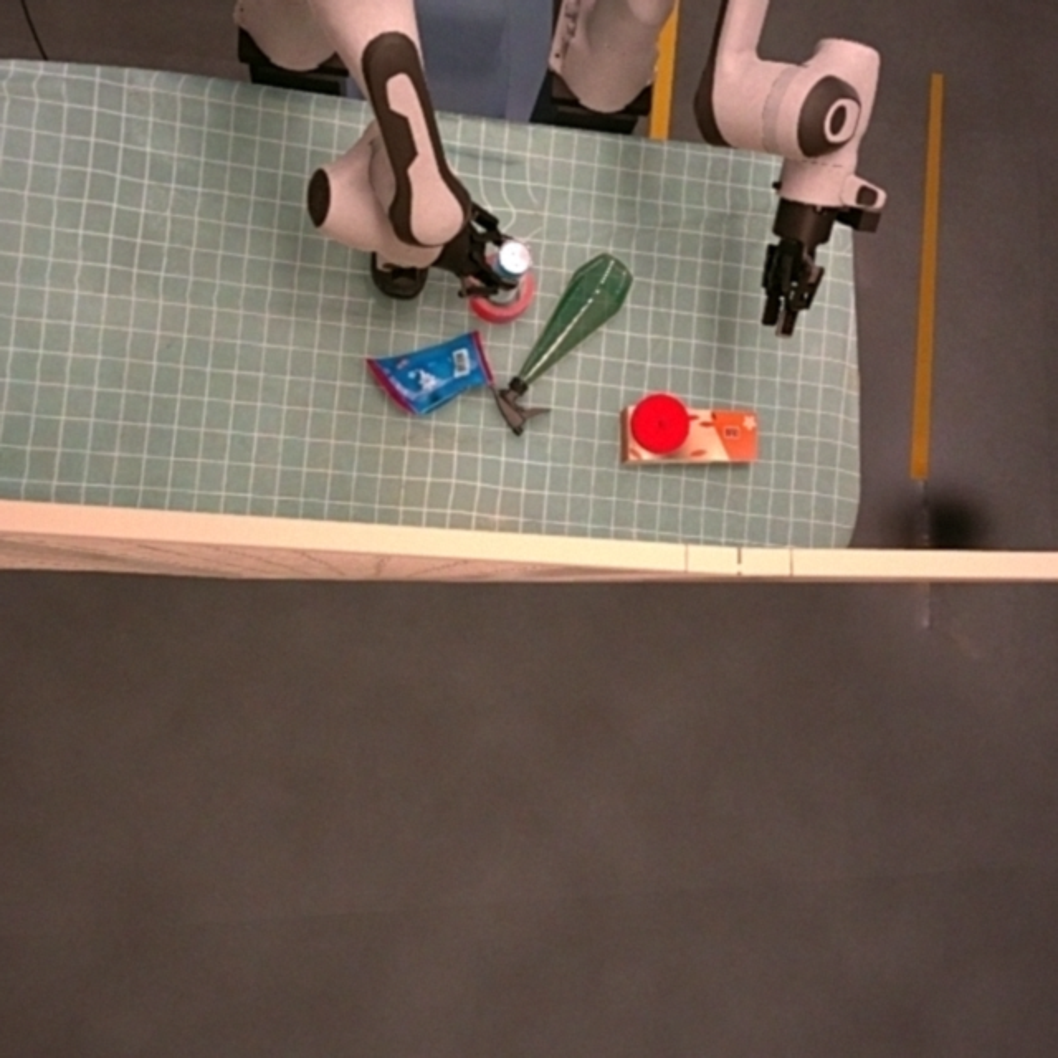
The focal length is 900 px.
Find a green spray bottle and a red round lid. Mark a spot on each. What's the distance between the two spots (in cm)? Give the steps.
Green spray bottle: at (592, 293), depth: about 140.3 cm
Red round lid: at (658, 427), depth: about 144.3 cm
Offset in the image plane: about 23.1 cm
Depth offset = 144.3 - 140.3 = 4.0 cm
Total distance = sqrt(offset in the image plane^2 + depth offset^2) = sqrt(23.1^2 + 4.0^2) = 23.4 cm
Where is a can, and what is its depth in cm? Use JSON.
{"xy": [505, 265], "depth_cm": 131.3}
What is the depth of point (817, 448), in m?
1.56
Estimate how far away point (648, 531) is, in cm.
149.4
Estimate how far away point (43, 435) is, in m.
1.33
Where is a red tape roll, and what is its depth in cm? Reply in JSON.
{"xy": [509, 314], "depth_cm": 142.5}
